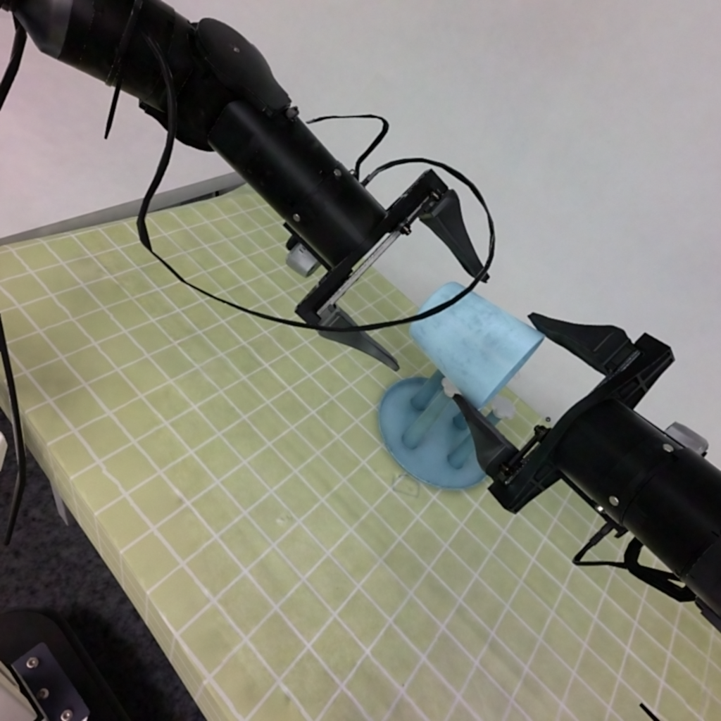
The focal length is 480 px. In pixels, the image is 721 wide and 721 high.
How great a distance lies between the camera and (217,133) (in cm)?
31.8

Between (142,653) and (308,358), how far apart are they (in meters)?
0.804

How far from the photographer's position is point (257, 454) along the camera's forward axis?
0.584 metres

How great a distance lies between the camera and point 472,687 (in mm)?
502

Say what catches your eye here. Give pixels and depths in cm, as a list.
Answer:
- light blue cup (477,348): 34.4 cm

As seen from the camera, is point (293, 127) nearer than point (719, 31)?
Yes

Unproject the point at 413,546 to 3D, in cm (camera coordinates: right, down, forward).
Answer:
(6.3, 22.2, 57.7)

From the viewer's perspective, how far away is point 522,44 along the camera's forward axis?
0.597 m

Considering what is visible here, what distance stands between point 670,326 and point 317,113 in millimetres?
648

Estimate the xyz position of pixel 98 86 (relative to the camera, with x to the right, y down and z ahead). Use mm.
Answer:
(-522, -546, 964)

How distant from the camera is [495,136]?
66.4 cm

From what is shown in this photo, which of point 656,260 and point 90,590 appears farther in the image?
point 90,590

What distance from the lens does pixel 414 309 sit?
0.860 metres

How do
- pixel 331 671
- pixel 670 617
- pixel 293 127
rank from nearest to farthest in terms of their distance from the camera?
pixel 293 127 < pixel 331 671 < pixel 670 617

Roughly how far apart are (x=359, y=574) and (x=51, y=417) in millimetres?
378

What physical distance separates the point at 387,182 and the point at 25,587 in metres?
1.112

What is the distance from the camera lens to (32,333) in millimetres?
582

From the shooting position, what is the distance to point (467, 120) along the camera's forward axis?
2.230ft
